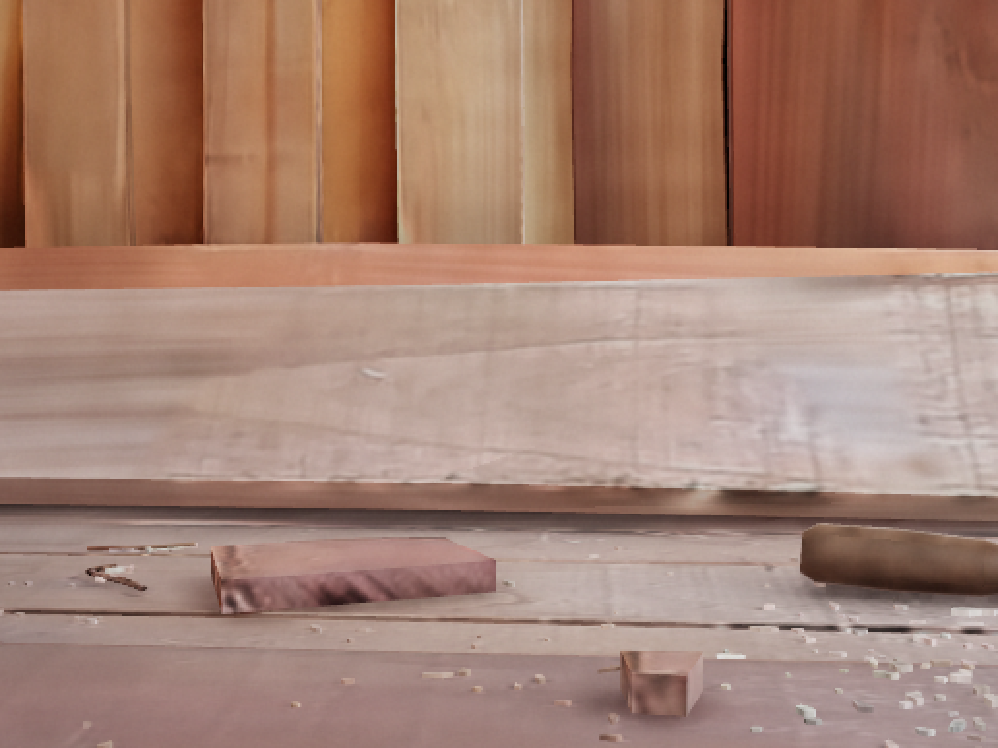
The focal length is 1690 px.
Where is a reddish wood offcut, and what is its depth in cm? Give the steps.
Location: (322, 561)
Edges: (213, 580), (493, 559)
Size in pixels = √((493 − 213)² + (580 − 559)²) = 281 px
Actual size ≈ 9.6 cm
Distance = focal length × actual size ÷ size in pixels = 1690 × 9.6 ÷ 281 = 57.7 cm
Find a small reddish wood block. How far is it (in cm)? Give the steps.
Location: (671, 673)
Edges: (620, 684), (702, 684)
Size in pixels = 702 − 620 = 82 px
Actual size ≈ 2.1 cm
Distance = focal length × actual size ÷ size in pixels = 1690 × 2.1 ÷ 82 = 43.3 cm
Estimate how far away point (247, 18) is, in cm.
82.5
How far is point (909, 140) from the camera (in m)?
0.79
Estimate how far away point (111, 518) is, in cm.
72.7
